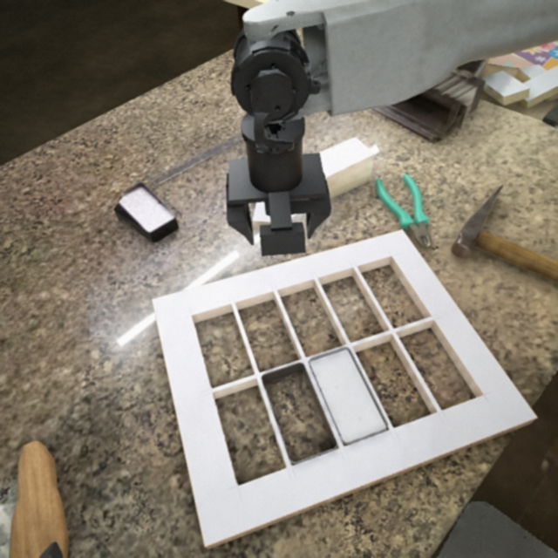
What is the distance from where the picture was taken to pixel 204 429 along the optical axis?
489 mm

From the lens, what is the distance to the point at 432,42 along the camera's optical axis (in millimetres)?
373

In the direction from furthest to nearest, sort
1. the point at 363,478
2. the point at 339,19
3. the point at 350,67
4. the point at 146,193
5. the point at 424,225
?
the point at 146,193 → the point at 424,225 → the point at 363,478 → the point at 350,67 → the point at 339,19

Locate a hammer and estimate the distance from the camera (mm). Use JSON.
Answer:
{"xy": [551, 272], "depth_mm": 601}

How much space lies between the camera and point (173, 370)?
533 mm

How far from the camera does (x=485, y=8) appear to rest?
36.8 centimetres

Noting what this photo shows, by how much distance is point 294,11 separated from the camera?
0.35m

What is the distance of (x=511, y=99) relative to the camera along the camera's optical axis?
86.6cm

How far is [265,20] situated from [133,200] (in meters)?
0.43

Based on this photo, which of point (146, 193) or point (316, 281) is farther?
point (146, 193)

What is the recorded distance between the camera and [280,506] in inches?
17.29

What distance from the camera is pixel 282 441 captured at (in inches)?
18.76

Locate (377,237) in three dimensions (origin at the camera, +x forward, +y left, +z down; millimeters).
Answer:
(650, -140, -59)

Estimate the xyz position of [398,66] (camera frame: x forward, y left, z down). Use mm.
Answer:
(381, -100, -177)

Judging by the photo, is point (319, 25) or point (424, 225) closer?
point (319, 25)

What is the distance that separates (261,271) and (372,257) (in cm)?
15.3

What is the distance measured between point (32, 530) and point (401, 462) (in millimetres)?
359

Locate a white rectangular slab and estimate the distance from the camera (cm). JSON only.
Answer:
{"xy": [357, 413], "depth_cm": 49.3}

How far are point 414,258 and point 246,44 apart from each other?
367mm
